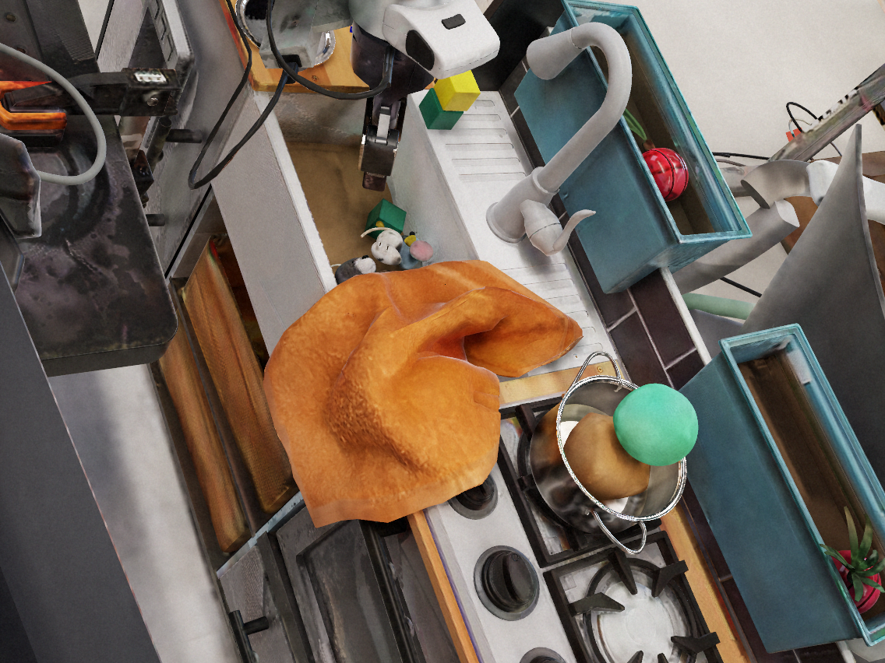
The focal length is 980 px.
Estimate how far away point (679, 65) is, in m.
2.361
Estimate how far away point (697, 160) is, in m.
0.911
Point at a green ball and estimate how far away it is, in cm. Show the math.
Position in the image: (656, 419)
Edges: (627, 395), (687, 455)
Span in pixels = sqrt((687 - 627)**2 + (455 - 395)**2) = 85 px
Physical span ~ 6.5 cm
Depth = focal length * physical span / span in pixels = 980 * 6.5 / 85 = 74.9 cm
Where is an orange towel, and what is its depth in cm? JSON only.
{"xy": [406, 435], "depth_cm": 76.5}
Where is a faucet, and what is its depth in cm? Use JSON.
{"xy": [564, 45], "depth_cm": 85.9}
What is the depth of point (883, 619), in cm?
78.0
